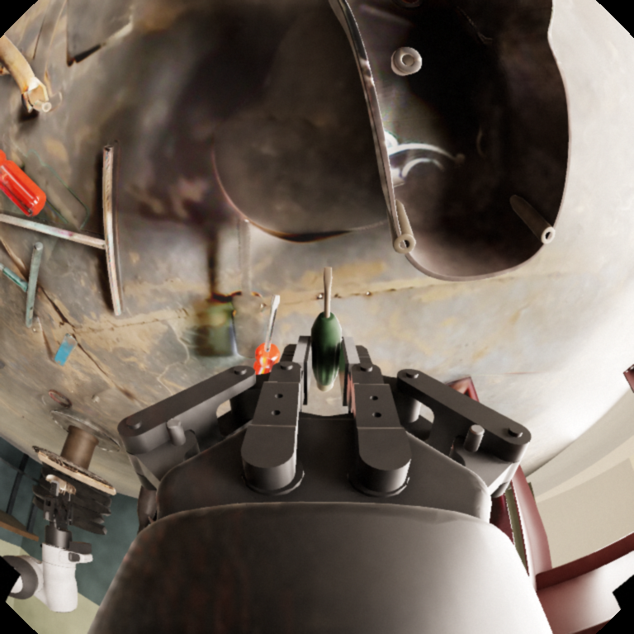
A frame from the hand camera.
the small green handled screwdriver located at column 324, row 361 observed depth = 15 centimetres
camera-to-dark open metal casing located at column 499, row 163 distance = 17 centimetres
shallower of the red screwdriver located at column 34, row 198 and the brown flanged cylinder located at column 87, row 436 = The red screwdriver
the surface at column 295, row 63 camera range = 14 centimetres
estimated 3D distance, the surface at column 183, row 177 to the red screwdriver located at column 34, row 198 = 16 centimetres
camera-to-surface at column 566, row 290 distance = 26 centimetres
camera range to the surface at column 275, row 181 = 20 centimetres
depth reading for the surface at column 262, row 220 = 22 centimetres
